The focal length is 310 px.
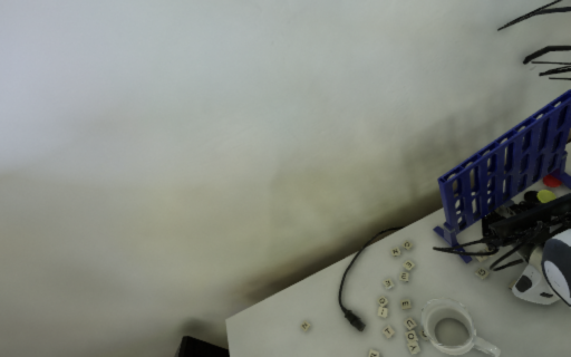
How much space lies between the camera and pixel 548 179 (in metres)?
0.675

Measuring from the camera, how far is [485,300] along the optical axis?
0.605 meters

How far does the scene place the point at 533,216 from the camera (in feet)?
1.645

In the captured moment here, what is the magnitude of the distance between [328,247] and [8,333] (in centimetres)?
89.4

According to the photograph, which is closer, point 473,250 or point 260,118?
point 260,118

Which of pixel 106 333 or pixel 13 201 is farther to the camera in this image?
pixel 106 333

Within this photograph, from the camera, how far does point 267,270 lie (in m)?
0.899

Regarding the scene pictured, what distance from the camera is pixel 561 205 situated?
49.2 cm

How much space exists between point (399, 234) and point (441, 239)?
9.1 centimetres

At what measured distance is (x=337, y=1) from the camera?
0.440m

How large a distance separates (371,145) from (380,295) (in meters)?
0.335

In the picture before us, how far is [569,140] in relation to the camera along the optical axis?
74.3 centimetres

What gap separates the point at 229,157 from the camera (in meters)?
0.589

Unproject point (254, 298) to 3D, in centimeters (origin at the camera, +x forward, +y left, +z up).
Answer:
(100.1, 9.8, -38.5)

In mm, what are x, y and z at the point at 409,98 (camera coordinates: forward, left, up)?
(584, -233, 149)

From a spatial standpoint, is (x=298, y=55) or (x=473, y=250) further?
(x=473, y=250)

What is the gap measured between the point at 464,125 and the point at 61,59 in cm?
72.5
